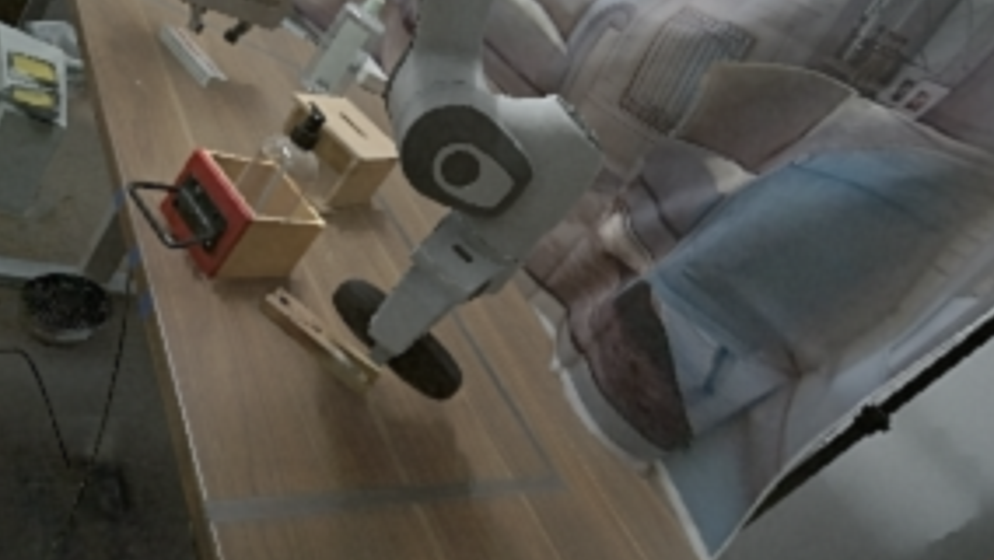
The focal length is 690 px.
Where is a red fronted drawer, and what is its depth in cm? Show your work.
Position in the image: (239, 243)
Opposite edges: (175, 178), (293, 266)
Size in the image = sqrt((293 - 175)^2 + (266 - 178)^2) = 147 px
True size ≈ 16.3 cm
Distance = focal length * true size / size in the image = 690 * 16.3 / 147 = 76.5 cm
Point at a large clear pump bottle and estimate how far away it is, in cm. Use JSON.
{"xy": [365, 33], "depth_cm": 134.1}
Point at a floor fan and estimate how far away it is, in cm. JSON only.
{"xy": [61, 295], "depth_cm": 166.2}
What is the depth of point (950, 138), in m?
0.808
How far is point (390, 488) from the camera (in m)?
0.674
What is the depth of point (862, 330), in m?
0.885
